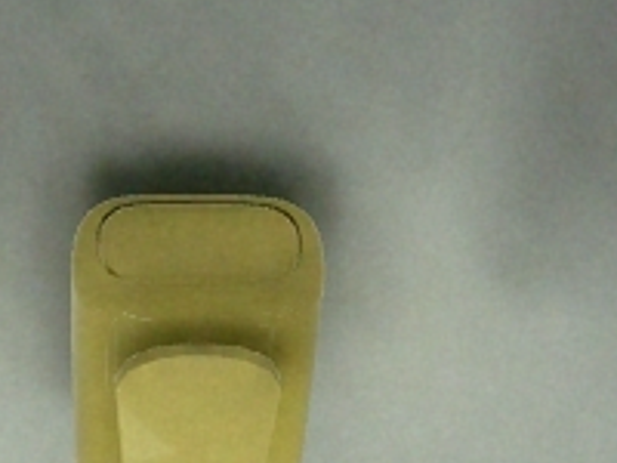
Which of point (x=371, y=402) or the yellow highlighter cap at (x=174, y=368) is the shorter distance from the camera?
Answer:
The yellow highlighter cap at (x=174, y=368)
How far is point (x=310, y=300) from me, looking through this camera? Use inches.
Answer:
5.7in
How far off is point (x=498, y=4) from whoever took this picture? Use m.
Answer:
0.135m
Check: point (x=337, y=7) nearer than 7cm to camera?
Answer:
No
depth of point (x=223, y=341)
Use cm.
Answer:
14.4cm
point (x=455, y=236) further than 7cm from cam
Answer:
Yes
